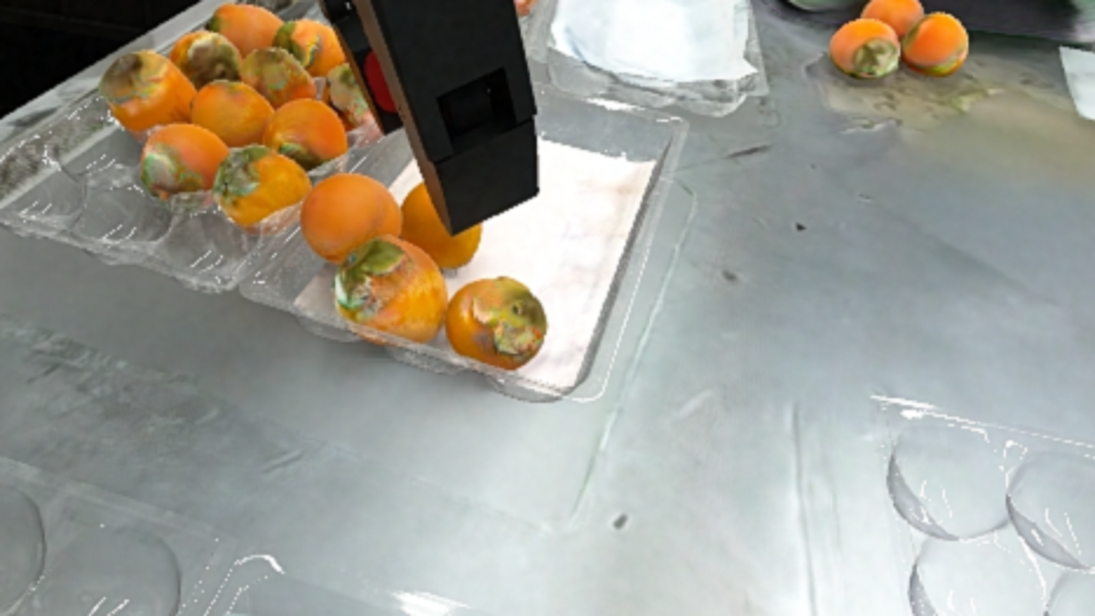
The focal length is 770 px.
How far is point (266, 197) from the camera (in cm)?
34.8
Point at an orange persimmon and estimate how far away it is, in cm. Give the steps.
Pixel: (270, 174)
Edge pixels: (227, 214), (284, 157)
Apparent size = √((284 − 227)² + (214 − 157)²) = 81 px
Real size ≈ 3.7 cm
Depth = focal length × real size / apparent size = 770 × 3.7 / 81 = 35.2 cm
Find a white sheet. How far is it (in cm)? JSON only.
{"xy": [692, 40], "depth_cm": 57.5}
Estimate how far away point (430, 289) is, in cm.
31.0
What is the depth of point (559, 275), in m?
0.373
